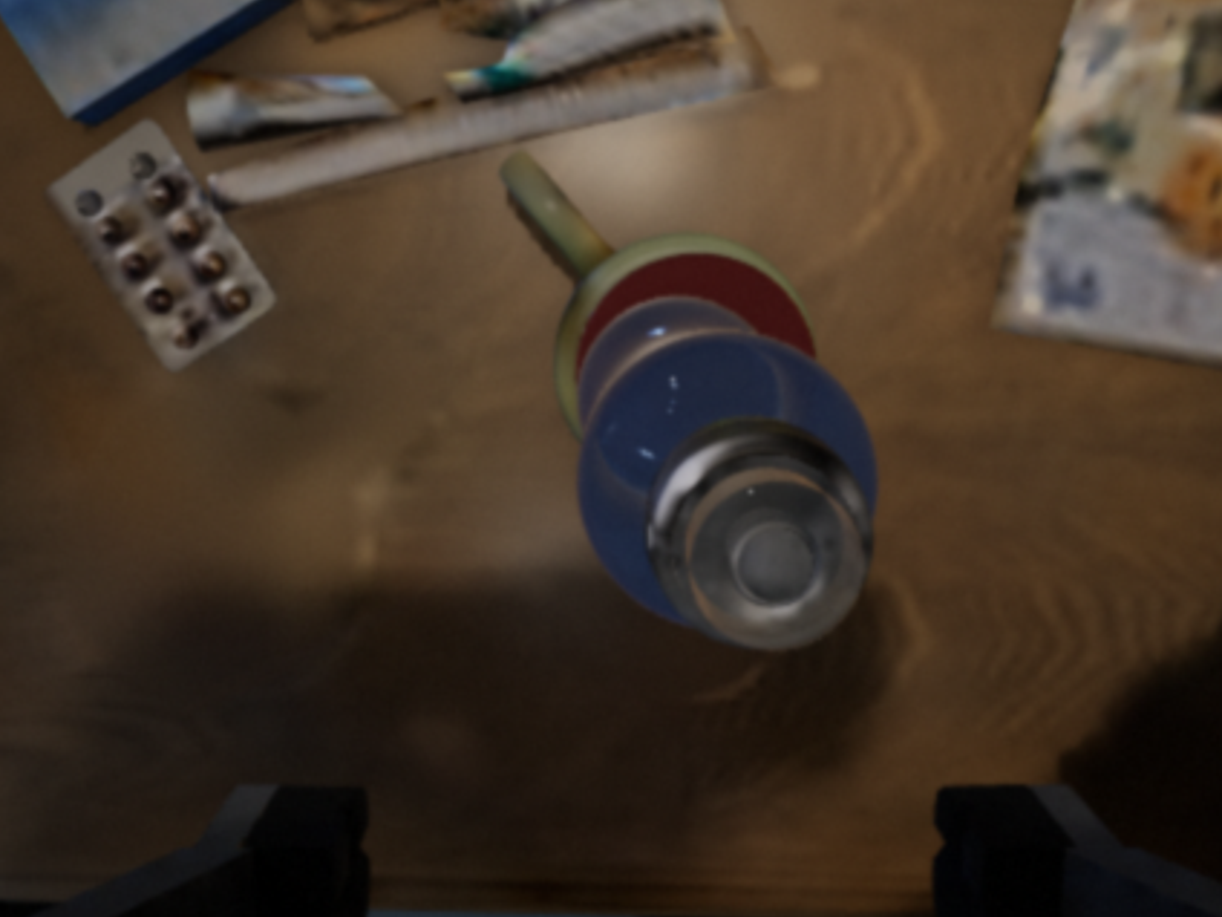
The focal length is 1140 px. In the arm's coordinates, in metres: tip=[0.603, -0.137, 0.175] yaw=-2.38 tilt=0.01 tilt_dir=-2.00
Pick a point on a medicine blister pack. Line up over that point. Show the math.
Medicine blister pack: pixel (157, 203)
Spot straight below the gripper: (628, 579)
Offset right in the picture ≈ -0.196 m
Offset up in the picture ≈ 0.092 m
Picture right, in the arm's axes = (cos(yaw), sin(yaw)) = (cos(-2.38), sin(-2.38)) = (-0.724, -0.690)
Picture up, in the arm's axes = (-sin(yaw), cos(yaw)) = (0.690, -0.724)
Move = offset right × picture right + offset up × picture up = -0.196 × (-0.724, -0.690) + 0.092 × (0.690, -0.724) = (0.205, 0.069) m
Target = tip + move = (0.603, -0.137) + (0.205, 0.069) = (0.808, -0.068) m
Distance to move = √(0.205² + 0.069²) = 0.216 m
Lined up before the move (within 0.02 m)? 0.216 ≥ 0.02, so no
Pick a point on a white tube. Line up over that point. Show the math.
White tube: pixel (641, 12)
Spot straight below the gripper: (628, 579)
Offset right in the picture ≈ 0.011 m
Offset up in the picture ≈ 0.169 m
Picture right, in the arm's axes = (cos(yaw), sin(yaw)) = (cos(-2.38), sin(-2.38)) = (-0.724, -0.690)
Picture up, in the arm's axes = (-sin(yaw), cos(yaw)) = (0.690, -0.724)
Move = offset right × picture right + offset up × picture up = 0.011 × (-0.724, -0.690) + 0.169 × (0.690, -0.724) = (0.109, -0.130) m
Target = tip + move = (0.603, -0.137) + (0.109, -0.130) = (0.712, -0.267) m
Distance to move = √(0.109² + (-0.130)²) = 0.170 m
Lined up before the move (within 0.02 m)? 0.170 ≥ 0.02, so no
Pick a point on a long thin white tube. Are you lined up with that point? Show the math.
Long thin white tube: pixel (672, 85)
Spot straight below the gripper: (628, 579)
Offset right in the picture ≈ 0.026 m
Offset up in the picture ≈ 0.141 m
Picture right, in the arm's axes = (cos(yaw), sin(yaw)) = (cos(-2.38), sin(-2.38)) = (-0.724, -0.690)
Picture up, in the arm's axes = (-sin(yaw), cos(yaw)) = (0.690, -0.724)
Move = offset right × picture right + offset up × picture up = 0.026 × (-0.724, -0.690) + 0.141 × (0.690, -0.724) = (0.078, -0.120) m
Target = tip + move = (0.603, -0.137) + (0.078, -0.120) = (0.681, -0.257) m
Distance to move = √(0.078² + (-0.120)²) = 0.143 m
Lined up (within 0.02 m)? 0.143 ≥ 0.02, so no
